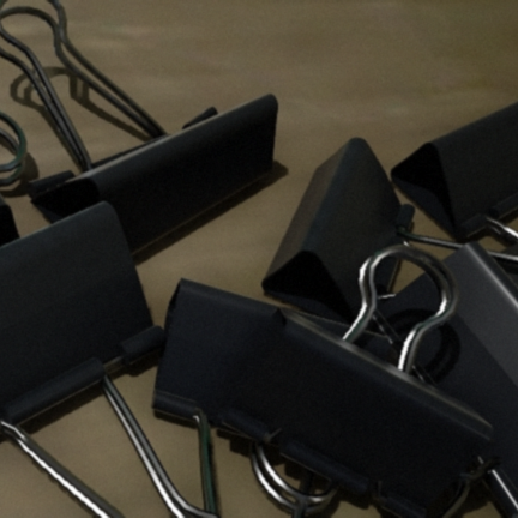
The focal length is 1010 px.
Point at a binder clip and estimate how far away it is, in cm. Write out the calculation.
Location: (457, 191)
Edges: (460, 127), (504, 242)
Span in pixels = √((504 - 460)² + (242 - 127)²) = 123 px
Real span ≈ 2.3 cm
Depth = focal length × real span / span in pixels = 1010 × 2.3 / 123 = 18.9 cm
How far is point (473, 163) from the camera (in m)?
0.189
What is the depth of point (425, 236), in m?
0.180
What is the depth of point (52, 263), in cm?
14.5
